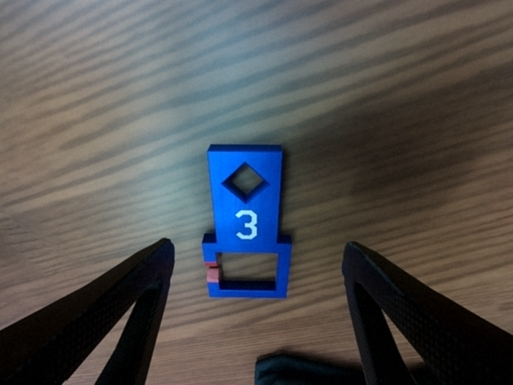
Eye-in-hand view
Operator: How far does the arm still need to advance before the fingertips are even with the blue key tag at pixel (258, 218)?
Robot: That'd be 1.9 centimeters.
Operator: Is the spot at (49, 259) left or right of the robot hand?
Robot: Left.
Operator: Lateral offset direction of the spot at (51, 301) relative to the TCP: left or right?
Robot: Left, judging by the image.
